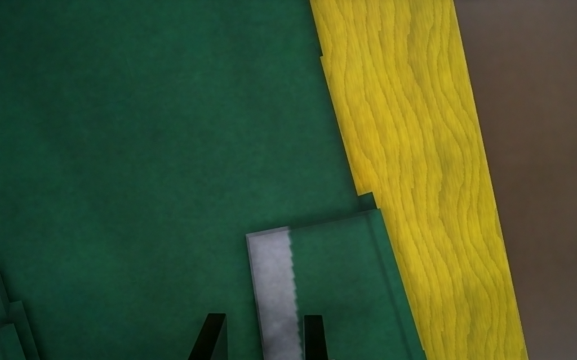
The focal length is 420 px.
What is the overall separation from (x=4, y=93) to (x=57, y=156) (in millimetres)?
31

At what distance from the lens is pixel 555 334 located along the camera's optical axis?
25.9 centimetres

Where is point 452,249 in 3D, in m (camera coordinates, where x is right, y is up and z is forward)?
(0.069, -0.029, 0.176)

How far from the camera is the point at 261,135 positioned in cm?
16.4

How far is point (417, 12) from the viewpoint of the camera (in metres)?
0.163

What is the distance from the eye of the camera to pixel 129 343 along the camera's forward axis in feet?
0.573

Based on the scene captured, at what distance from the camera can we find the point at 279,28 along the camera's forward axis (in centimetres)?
15.9

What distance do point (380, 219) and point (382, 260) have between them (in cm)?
1.7

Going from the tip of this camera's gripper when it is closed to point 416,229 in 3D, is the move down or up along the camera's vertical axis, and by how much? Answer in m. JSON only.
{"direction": "up", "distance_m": 0.040}

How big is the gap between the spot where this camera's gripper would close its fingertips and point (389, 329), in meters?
0.052

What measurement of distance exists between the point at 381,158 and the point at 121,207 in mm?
106

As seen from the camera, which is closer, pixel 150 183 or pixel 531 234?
pixel 150 183

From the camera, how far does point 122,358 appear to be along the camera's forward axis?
0.576 ft

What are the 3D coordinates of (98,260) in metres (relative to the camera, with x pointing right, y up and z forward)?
(-0.077, -0.033, 0.170)

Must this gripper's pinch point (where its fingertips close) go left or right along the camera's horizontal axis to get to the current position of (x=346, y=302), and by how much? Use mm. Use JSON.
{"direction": "right", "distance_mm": 32}

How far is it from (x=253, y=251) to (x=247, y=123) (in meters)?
0.050

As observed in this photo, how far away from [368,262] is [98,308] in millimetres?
112

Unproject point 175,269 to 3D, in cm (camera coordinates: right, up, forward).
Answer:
(-4.6, -3.7, 17.1)

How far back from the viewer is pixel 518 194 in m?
0.247

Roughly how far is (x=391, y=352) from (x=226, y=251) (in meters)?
0.080

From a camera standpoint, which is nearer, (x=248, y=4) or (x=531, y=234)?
(x=248, y=4)

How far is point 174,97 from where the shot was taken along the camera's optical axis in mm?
162

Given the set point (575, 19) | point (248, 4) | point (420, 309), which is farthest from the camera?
point (575, 19)

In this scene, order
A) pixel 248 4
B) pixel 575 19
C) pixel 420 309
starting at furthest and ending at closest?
pixel 575 19 > pixel 420 309 > pixel 248 4

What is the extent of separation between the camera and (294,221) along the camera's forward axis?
0.169m

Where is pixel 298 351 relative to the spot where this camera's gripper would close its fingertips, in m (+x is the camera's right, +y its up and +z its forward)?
(0.013, -0.010, 0.015)

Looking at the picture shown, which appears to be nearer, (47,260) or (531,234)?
(47,260)
